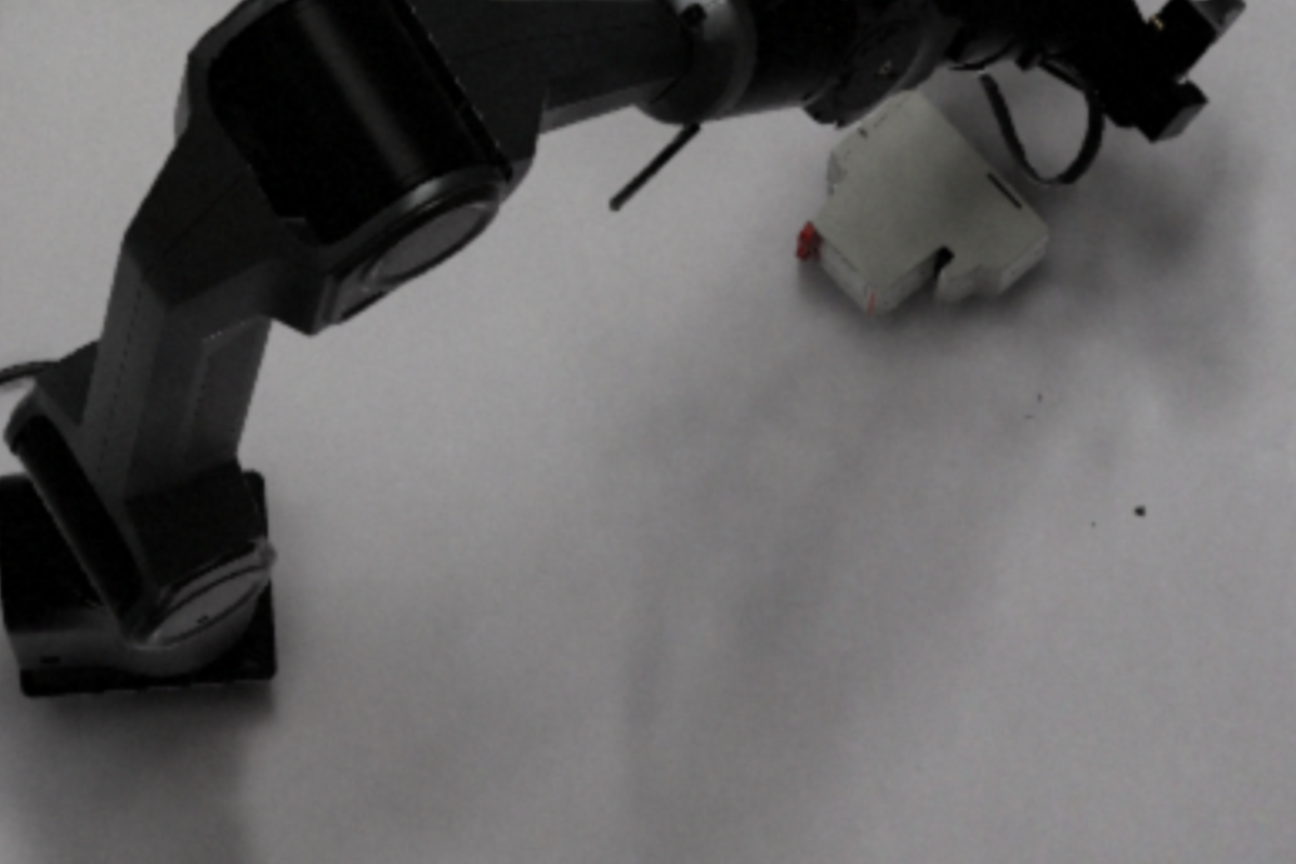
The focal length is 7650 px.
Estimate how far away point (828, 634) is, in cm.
284.2
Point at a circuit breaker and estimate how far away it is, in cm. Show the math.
Location: (932, 212)
Opposite edges: (833, 147), (974, 294)
Size in pixels = √((974 − 833)² + (294 − 147)²) = 204 px
Real size ≈ 7.8 cm
Depth = focal length × real size / size in pixels = 7650 × 7.8 / 204 = 292.5 cm
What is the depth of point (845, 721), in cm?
283.0
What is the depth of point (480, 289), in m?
2.888
